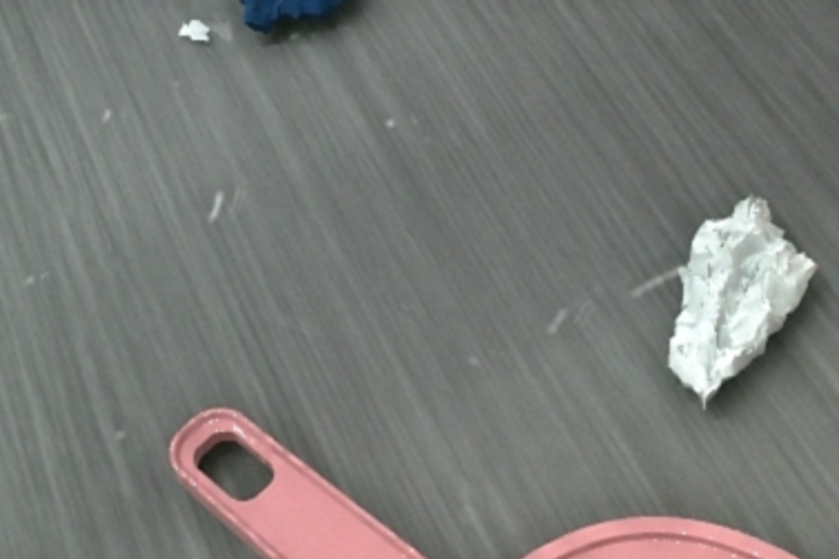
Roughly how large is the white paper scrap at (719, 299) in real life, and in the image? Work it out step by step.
Physical size ≈ 3.5 cm
Opposite edges: (670, 346), (784, 240)
Size in the image = √((784 − 670)² + (346 − 240)²) = 156 px
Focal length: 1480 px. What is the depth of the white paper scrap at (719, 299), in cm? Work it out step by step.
Distance = focal length × physical size / size in the image = 1480 × 3.5 / 156 = 33.2 cm
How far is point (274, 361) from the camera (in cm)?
35.4
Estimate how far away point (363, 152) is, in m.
0.384
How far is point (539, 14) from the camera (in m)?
0.399
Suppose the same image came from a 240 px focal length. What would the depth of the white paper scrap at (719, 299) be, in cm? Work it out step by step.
Distance = focal length × physical size / size in the image = 240 × 3.5 / 156 = 5.4 cm
